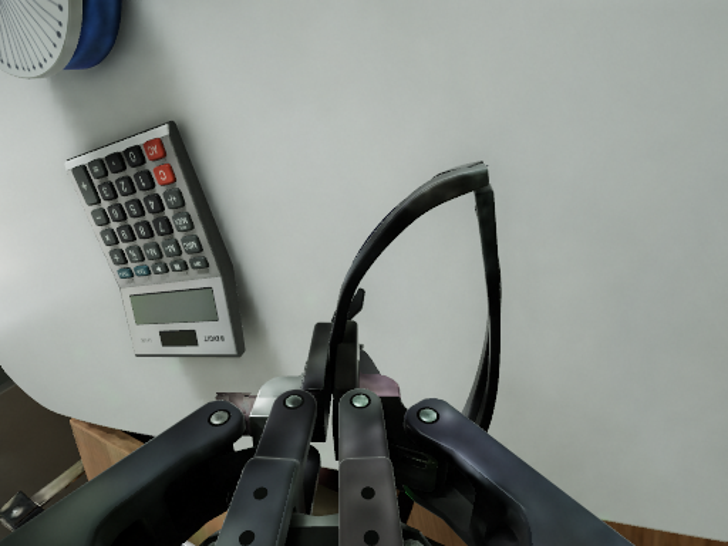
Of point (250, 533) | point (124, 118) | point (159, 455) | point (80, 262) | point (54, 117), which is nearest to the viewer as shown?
point (250, 533)

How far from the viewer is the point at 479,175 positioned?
0.381 ft

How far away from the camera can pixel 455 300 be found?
0.711 ft

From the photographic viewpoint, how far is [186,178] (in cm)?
23.7

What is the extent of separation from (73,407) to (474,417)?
46.8 centimetres

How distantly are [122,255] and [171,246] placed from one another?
4.9cm

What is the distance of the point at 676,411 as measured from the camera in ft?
0.646

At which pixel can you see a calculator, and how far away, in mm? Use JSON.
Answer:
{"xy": [185, 275], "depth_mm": 267}

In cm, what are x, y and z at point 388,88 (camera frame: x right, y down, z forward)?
(1.1, -8.0, 18.4)

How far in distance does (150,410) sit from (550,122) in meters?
0.398

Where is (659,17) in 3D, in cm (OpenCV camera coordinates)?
(9.8, -8.5, 14.1)

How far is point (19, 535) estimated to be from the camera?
82 mm

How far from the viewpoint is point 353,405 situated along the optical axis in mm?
112

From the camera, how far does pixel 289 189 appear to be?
0.744ft

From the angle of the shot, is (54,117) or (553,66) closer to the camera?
(553,66)

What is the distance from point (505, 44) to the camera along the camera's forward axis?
6.32 inches

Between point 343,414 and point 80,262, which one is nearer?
point 343,414

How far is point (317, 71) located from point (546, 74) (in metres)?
0.098
